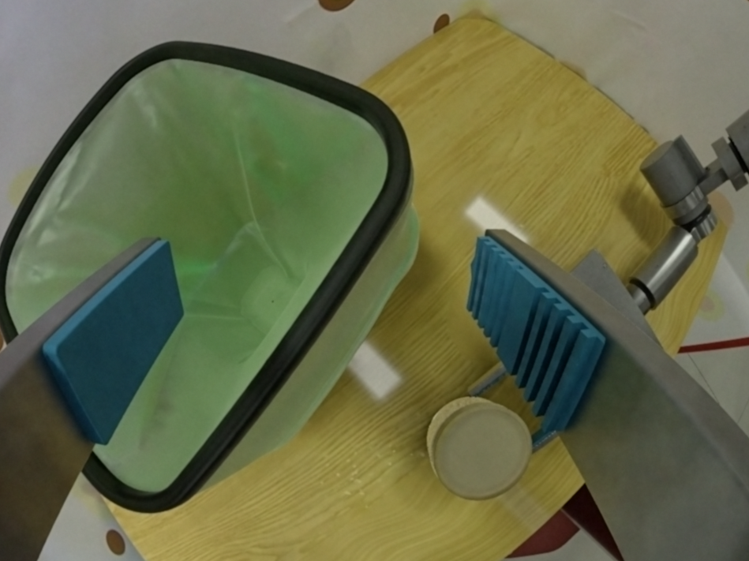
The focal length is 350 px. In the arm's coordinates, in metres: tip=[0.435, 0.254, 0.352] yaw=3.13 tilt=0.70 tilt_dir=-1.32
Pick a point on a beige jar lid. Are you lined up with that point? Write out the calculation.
Beige jar lid: pixel (485, 464)
Spot straight below the gripper: (387, 340)
Error right in the image ≈ 0.082 m
Error up in the image ≈ -0.112 m
Image right, in the arm's axes = (cos(yaw), sin(yaw)) = (cos(3.13), sin(3.13)) = (-1.000, 0.012)
Image up, in the arm's axes = (-sin(yaw), cos(yaw)) = (-0.012, -1.000)
Move = error right × image right + error up × image up = 0.082 × (-1.000, 0.012) + (-0.112) × (-0.012, -1.000) = (-0.081, 0.113) m
New position = tip + move = (0.435, 0.254) + (-0.081, 0.113) = (0.354, 0.367) m
Distance to move = √((-0.081)² + 0.113²) = 0.139 m
Lined up (within 0.02 m)? 0.139 ≥ 0.02, so no
